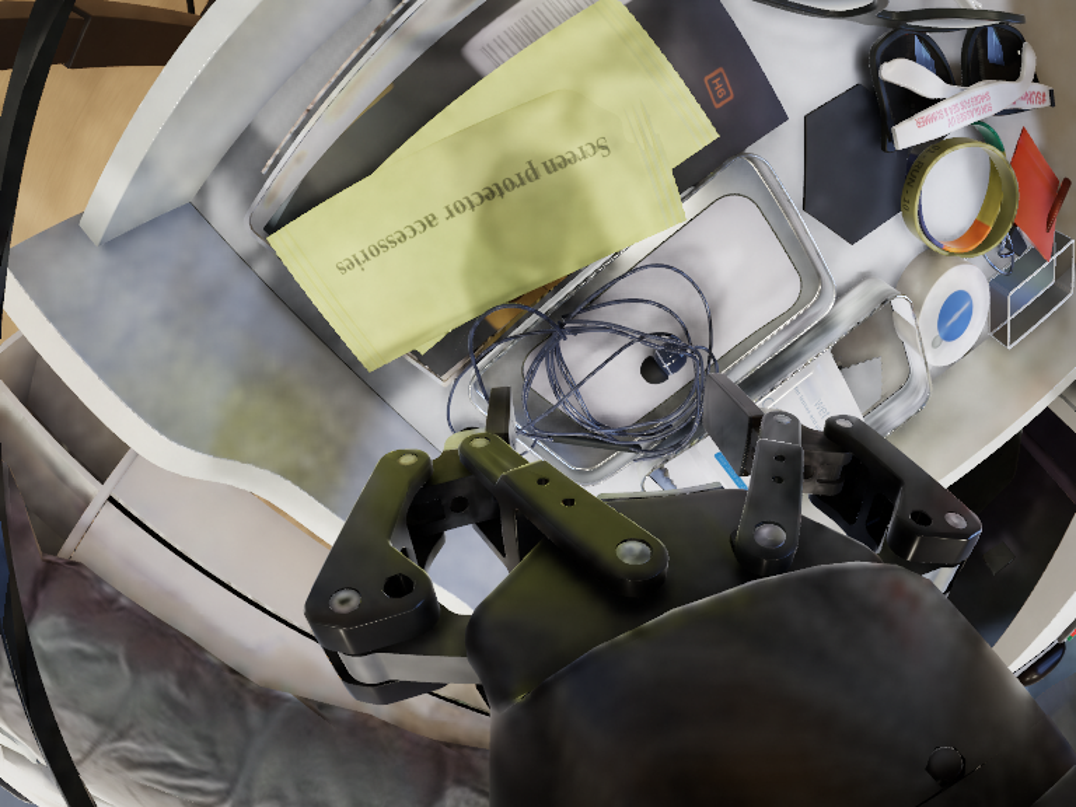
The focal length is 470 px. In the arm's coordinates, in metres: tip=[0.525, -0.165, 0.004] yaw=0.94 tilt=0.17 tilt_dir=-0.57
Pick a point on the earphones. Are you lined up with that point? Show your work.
Earphones: pixel (666, 360)
Going straight down, the gripper lands at: (596, 364)
Gap right in the picture ~ 0.027 m
Gap up in the picture ~ 0.005 m
Picture right, in the arm's axes = (cos(yaw), sin(yaw)) = (cos(0.94), sin(0.94)) = (0.590, 0.808)
Picture up, in the arm's axes = (-sin(yaw), cos(yaw)) = (-0.808, 0.590)
Move = gap right * picture right + gap up * picture up = 0.027 * (0.590, 0.808) + 0.005 * (-0.808, 0.590) = (0.012, 0.025) m
Goal = tip + move = (0.525, -0.165) + (0.012, 0.025) = (0.537, -0.140) m
Distance to move = sqrt(0.012**2 + 0.025**2) = 0.028 m
Lined up (within 0.02 m)? 0.028 >= 0.02, so no
